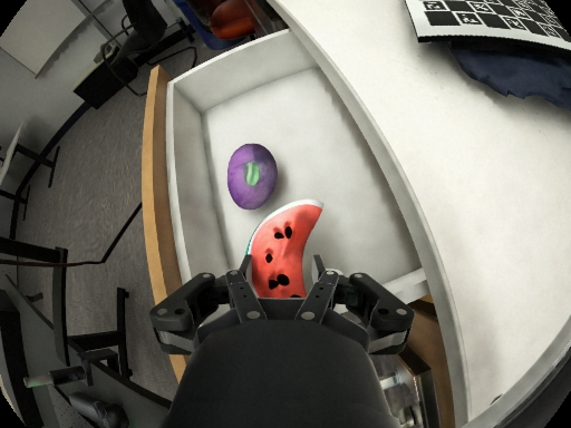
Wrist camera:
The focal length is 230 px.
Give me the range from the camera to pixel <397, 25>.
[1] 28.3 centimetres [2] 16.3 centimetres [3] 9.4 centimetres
2
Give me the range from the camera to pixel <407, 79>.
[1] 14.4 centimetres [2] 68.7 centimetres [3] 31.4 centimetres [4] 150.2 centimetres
1
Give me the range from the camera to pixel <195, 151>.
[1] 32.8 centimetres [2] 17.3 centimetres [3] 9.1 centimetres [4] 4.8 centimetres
1
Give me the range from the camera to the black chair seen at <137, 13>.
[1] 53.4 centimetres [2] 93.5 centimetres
2
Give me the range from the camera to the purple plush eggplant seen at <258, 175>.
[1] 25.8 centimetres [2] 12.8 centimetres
1
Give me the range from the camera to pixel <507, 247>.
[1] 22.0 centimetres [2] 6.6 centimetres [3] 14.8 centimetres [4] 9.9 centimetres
4
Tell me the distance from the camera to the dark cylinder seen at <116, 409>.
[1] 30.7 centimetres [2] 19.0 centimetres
2
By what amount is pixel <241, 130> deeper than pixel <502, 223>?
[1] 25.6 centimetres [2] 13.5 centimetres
1
